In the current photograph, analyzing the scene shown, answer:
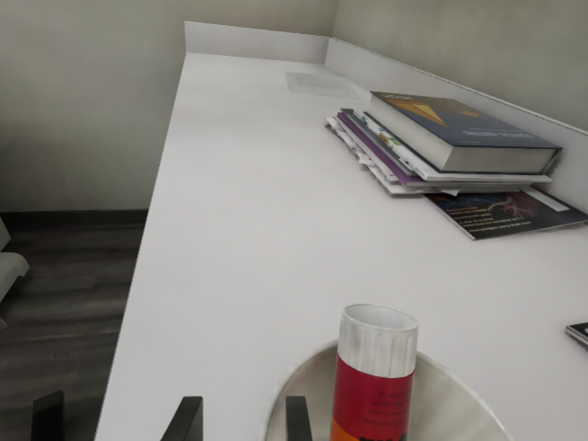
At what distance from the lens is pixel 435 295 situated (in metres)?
0.292

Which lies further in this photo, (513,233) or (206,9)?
(206,9)

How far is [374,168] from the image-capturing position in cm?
48.6

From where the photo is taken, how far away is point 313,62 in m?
1.322

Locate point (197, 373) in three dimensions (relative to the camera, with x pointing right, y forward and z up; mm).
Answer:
(-65, 201, -102)

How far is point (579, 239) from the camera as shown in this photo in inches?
16.20

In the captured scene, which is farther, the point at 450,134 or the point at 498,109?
the point at 498,109

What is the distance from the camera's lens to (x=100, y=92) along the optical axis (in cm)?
120.7

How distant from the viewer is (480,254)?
35.5 centimetres

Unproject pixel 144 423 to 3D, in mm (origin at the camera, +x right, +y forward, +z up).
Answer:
(-87, 173, -118)

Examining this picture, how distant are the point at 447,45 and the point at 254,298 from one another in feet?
2.425

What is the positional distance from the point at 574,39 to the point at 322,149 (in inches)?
15.54

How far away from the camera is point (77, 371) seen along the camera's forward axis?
0.978 meters

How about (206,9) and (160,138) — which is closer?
(206,9)

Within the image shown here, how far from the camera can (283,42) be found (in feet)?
4.092

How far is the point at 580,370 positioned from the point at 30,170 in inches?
70.70

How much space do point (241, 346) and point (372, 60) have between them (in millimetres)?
992
